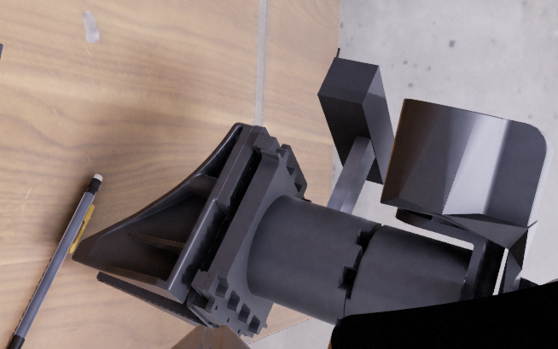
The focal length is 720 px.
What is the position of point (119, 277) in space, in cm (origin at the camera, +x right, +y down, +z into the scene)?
(-8.5, 5.5, 38.3)

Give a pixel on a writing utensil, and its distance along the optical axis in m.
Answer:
(82, 211), 0.469 m

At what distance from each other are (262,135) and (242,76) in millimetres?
317

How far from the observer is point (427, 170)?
0.33 metres

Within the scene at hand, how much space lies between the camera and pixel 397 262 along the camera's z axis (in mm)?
345

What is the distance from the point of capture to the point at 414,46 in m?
0.90

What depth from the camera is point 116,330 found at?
20.62 inches

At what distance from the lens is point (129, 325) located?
1.766 ft

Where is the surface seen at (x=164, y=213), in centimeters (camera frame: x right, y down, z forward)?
(-6.4, 2.2, 39.7)

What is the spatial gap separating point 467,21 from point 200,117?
412 millimetres

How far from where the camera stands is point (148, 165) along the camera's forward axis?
1.799ft

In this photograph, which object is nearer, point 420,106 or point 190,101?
point 420,106

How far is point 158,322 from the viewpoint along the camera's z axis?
1.886 feet

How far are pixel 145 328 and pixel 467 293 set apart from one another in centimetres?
29.9

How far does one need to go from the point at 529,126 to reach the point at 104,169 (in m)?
0.29

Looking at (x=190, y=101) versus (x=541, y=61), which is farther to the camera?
(x=541, y=61)

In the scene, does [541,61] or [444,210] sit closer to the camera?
[444,210]

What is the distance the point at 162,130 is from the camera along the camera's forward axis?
564mm
